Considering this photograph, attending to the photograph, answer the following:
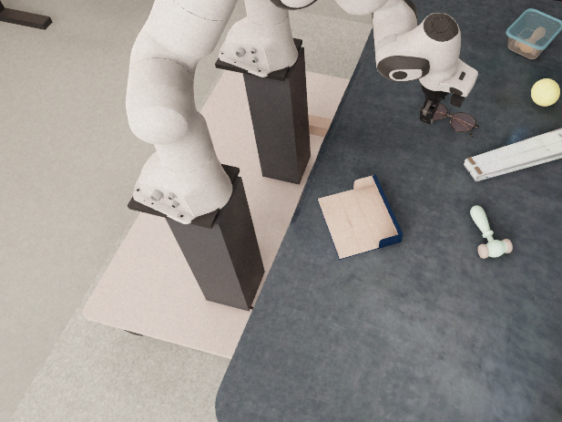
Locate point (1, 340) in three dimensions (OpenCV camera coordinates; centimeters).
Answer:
(-94.7, 44.3, 191.2)

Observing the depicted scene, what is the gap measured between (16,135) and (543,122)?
7.233 ft

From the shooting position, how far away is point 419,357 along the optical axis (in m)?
0.97

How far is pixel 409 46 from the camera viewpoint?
3.299 feet

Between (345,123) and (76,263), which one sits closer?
(345,123)

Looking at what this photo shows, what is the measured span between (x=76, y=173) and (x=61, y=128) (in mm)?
289

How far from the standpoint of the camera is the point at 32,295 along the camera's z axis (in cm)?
199.8

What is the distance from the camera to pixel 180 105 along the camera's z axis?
882 mm

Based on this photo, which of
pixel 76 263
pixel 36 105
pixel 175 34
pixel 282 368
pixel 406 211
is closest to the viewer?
pixel 175 34

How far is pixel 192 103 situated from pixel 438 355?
2.152 feet

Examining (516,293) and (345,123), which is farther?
(345,123)

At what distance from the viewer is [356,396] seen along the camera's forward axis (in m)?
0.94

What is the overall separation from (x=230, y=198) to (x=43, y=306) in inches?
43.45

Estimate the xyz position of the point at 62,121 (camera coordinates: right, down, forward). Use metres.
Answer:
(-0.983, -0.408, 2.489)

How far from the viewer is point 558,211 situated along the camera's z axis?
1.12 metres

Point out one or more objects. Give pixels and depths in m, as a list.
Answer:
- eyeglasses (462, 121): 1.268 m
- long white flat bar (506, 159): 1.189 m
- light green toy hammer (479, 216): 1.097 m

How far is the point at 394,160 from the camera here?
1.24 metres

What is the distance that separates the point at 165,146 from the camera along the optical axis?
39.69 inches
